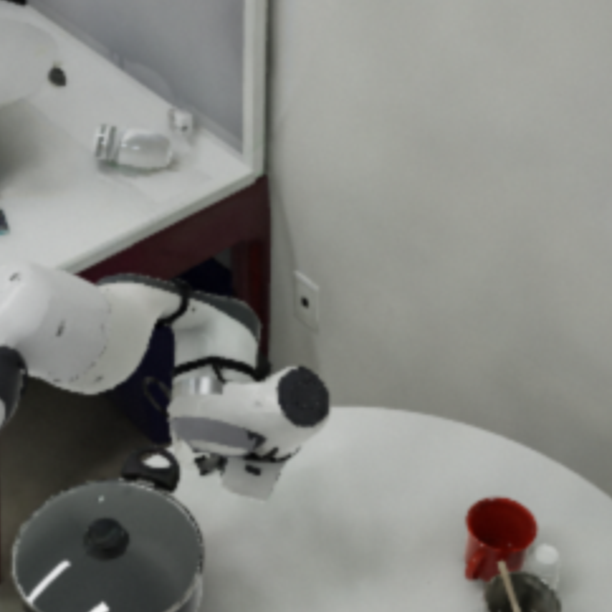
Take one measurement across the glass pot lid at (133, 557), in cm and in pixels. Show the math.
Real size ~ 24.9 cm
Endpoints: (10, 557), (204, 557)
Size in the image = 204 - 10 = 194 px
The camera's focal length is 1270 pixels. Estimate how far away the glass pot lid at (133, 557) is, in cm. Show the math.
Depth = focal length * real size / size in the image = 1270 * 24.9 / 194 = 163.0 cm
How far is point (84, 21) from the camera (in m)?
2.72
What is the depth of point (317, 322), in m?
2.54
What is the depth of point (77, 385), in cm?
128.0
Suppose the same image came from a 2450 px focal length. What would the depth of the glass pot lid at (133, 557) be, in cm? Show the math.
Depth = focal length * real size / size in the image = 2450 * 24.9 / 194 = 314.5 cm
